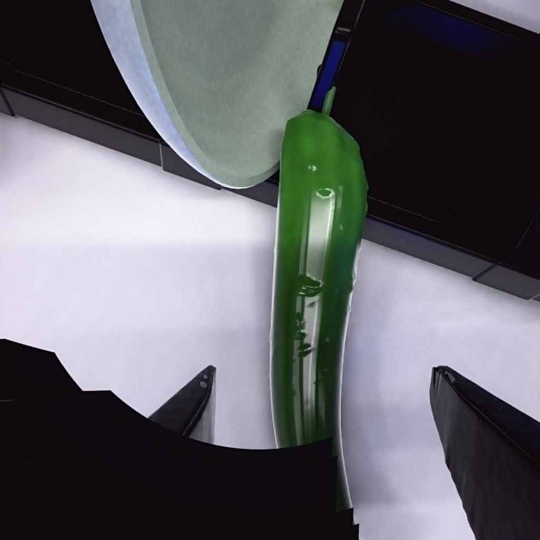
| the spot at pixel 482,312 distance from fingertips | 12 cm |
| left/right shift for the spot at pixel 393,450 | 3 cm right |
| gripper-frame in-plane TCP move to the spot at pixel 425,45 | 6 cm right, 8 cm up |
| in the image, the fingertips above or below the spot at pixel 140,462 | above |
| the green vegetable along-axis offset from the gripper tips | 5 cm |
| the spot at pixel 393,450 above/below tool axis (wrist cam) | 6 cm down |
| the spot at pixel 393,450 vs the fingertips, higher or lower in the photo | lower |
